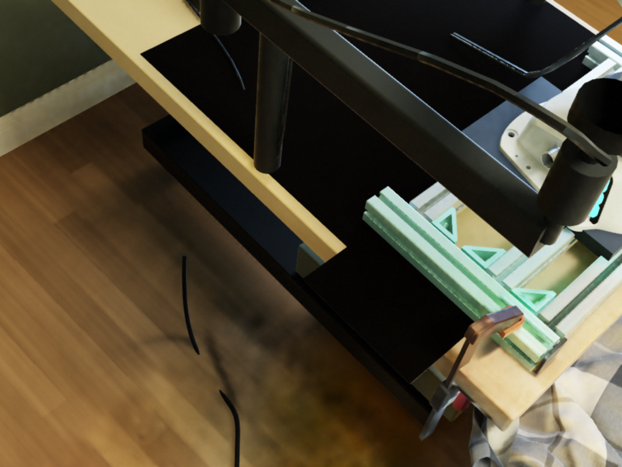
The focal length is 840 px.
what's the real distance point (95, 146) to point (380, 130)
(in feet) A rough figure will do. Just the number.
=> 5
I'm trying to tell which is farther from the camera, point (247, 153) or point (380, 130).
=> point (247, 153)
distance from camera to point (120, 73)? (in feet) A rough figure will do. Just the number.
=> 7
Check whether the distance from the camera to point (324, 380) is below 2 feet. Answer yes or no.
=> No.
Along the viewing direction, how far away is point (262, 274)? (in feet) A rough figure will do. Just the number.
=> 6
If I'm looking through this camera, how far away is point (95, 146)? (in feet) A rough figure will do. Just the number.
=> 7
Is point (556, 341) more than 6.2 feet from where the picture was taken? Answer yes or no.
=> No.
